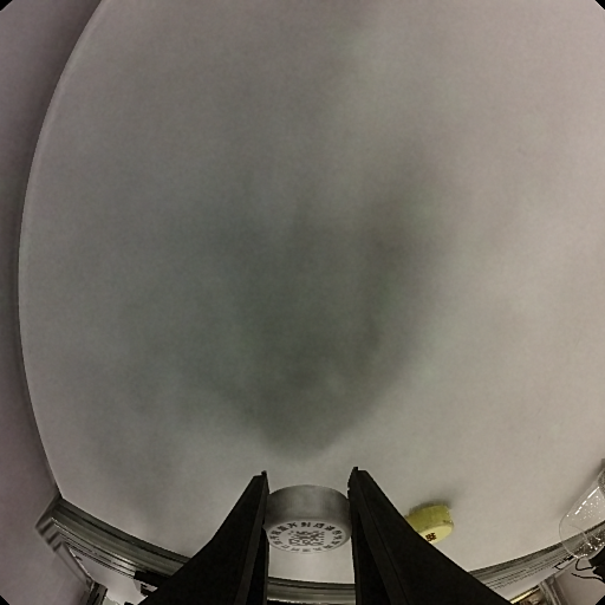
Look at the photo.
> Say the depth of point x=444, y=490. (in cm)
12.0 centimetres
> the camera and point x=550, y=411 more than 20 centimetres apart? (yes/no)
no
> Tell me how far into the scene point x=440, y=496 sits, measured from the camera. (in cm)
12.2 centimetres
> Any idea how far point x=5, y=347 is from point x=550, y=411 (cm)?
28.2 centimetres
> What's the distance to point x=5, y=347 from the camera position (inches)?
3.5 inches
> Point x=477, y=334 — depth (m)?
0.091 metres
